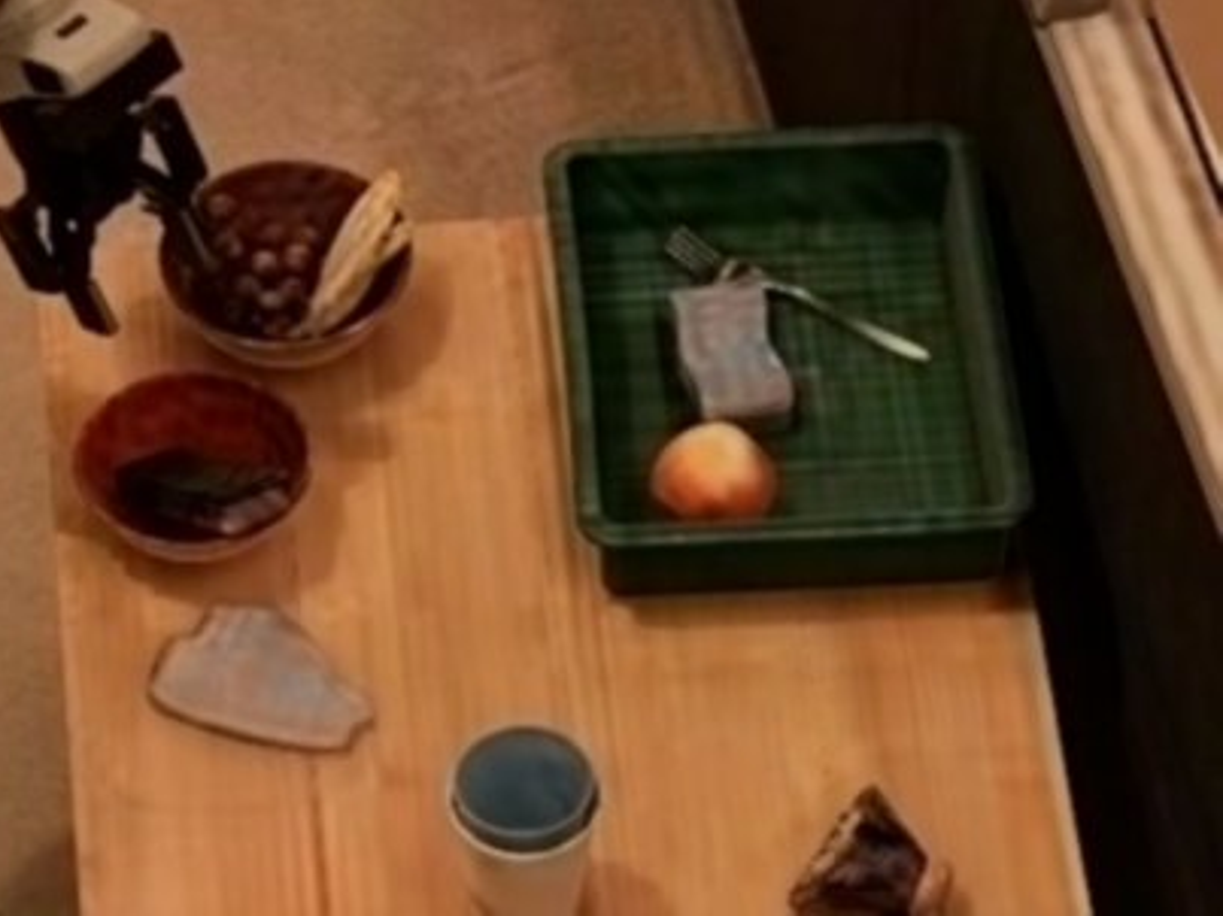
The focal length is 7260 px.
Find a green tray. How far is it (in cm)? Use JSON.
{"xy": [887, 465], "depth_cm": 450.9}
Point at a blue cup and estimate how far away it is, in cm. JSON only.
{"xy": [553, 790], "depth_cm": 424.6}
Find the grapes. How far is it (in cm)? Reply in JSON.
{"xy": [262, 319], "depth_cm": 457.1}
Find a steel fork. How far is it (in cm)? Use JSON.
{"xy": [908, 350], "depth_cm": 456.9}
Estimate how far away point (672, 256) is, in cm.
463.3
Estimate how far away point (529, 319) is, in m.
4.605
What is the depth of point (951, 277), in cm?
460.3
